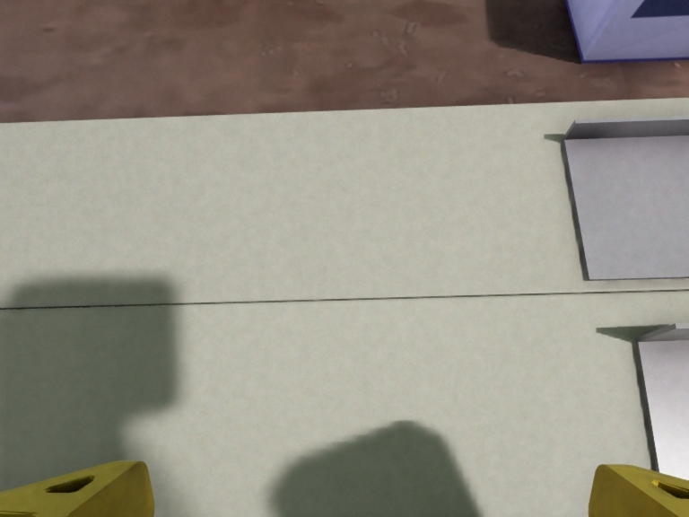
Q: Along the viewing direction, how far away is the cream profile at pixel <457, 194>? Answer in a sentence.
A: In camera coordinates, the cream profile at pixel <457, 194> has a depth of 17 centimetres.
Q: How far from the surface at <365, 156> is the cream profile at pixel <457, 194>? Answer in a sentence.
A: The Euclidean distance from the cream profile at pixel <457, 194> to the surface at <365, 156> measures 4 centimetres.
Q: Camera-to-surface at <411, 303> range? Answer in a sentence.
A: From the lens, the surface at <411, 303> is about 15 centimetres away.
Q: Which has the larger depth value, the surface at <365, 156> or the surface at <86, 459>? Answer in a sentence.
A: Between the surface at <365, 156> and the surface at <86, 459>, the one lying at greater depth is the surface at <365, 156>.
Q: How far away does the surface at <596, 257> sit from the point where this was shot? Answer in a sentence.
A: The camera is separated from the surface at <596, 257> by 15 centimetres.
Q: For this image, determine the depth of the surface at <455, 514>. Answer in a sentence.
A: The range from the camera to the surface at <455, 514> is 13 centimetres.
